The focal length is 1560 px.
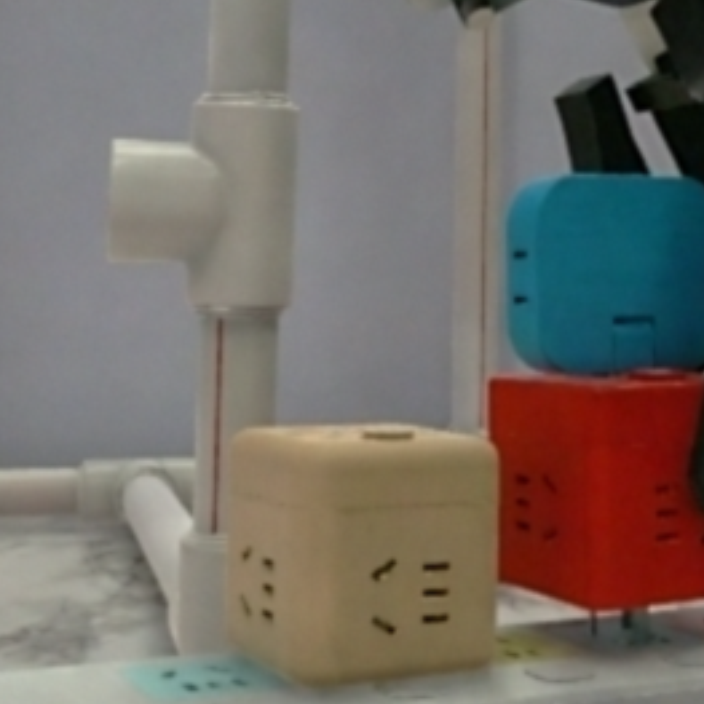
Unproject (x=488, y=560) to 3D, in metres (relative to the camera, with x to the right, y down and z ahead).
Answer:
(0.035, 0.052, 0.398)

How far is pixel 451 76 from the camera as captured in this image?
978mm

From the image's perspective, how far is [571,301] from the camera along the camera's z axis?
43.2cm

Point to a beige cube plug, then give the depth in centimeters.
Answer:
(330, 576), 37.9 centimeters

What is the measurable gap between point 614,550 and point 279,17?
7.59 inches

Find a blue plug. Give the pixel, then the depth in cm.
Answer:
(651, 293), 44.3 cm

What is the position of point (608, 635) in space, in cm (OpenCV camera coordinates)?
(7.3, 8.0, 44.9)

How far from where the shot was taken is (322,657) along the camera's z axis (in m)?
0.380

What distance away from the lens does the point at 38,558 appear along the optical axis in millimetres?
750

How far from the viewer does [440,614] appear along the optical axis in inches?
15.46

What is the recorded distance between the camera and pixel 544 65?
0.971 metres

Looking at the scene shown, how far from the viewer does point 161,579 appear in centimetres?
60.0

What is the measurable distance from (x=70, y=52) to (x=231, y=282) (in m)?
0.574

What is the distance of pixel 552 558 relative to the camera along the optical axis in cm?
42.9
